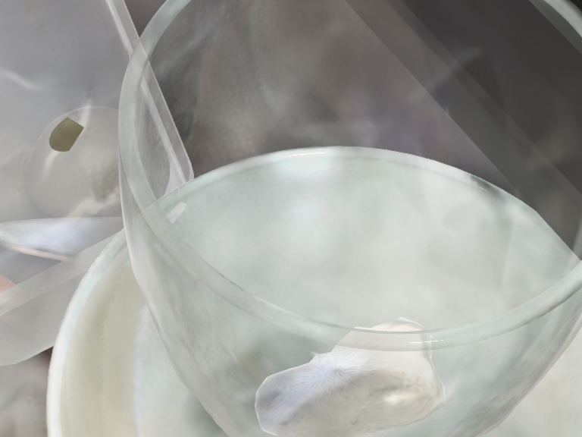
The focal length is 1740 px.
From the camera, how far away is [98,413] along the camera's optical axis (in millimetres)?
433

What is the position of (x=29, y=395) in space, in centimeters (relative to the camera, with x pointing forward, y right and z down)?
(48.8, -7.3, 5.0)

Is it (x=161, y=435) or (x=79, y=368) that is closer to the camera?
(x=79, y=368)

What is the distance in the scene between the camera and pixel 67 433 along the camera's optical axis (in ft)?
1.340

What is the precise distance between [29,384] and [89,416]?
6.7 cm

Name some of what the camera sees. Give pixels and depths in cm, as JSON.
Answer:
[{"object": "small olive-beige scrap", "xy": [64, 130], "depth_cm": 51.0}]

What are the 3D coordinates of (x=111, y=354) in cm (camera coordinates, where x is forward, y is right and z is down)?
(43.8, -4.5, 3.4)

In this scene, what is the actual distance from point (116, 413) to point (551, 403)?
112 millimetres

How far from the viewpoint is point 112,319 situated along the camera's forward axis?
1.426ft

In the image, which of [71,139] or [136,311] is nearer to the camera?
[136,311]

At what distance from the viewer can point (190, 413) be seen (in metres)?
0.461

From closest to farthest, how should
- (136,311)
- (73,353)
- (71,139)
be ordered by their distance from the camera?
(73,353)
(136,311)
(71,139)

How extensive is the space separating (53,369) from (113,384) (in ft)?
0.128

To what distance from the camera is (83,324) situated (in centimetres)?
41.9

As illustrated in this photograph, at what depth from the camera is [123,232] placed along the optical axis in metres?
0.425

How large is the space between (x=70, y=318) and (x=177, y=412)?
0.195 ft

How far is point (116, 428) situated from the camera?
17.35 inches

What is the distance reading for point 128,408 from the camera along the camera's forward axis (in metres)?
0.446
